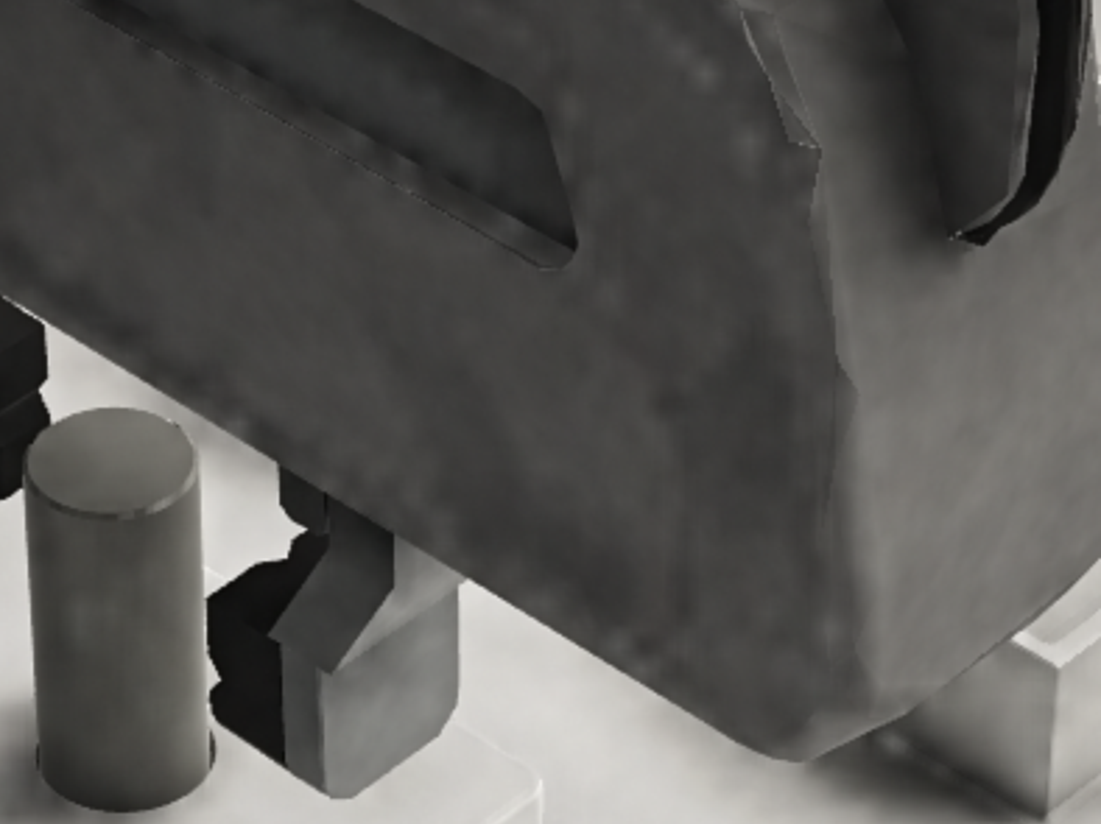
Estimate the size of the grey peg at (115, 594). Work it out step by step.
Real size ≈ 3.9 cm
Opposite edges: (109, 407), (123, 812)
Apparent size = √((123 - 109)² + (812 - 407)²) = 405 px
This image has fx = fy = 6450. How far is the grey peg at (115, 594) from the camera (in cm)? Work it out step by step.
Distance from the camera = focal length × real size / apparent size = 6450 × 3.9 / 405 = 62.1 cm
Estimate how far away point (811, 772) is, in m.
0.623
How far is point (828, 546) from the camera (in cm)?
48.7
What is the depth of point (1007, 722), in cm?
61.2
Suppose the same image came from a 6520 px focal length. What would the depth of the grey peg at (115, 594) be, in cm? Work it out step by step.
Distance from the camera = focal length × real size / apparent size = 6520 × 3.9 / 405 = 62.8 cm
